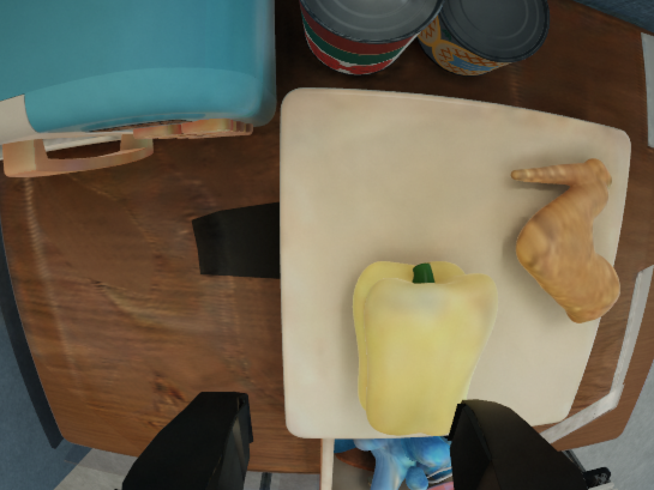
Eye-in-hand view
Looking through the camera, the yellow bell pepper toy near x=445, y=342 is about 110mm away.
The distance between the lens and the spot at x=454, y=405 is 118mm.
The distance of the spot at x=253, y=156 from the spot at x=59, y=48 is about 156mm.
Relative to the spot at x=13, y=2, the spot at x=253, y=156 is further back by 160mm.
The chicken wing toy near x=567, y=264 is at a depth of 122mm.
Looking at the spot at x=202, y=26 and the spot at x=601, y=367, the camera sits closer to the spot at x=202, y=26.
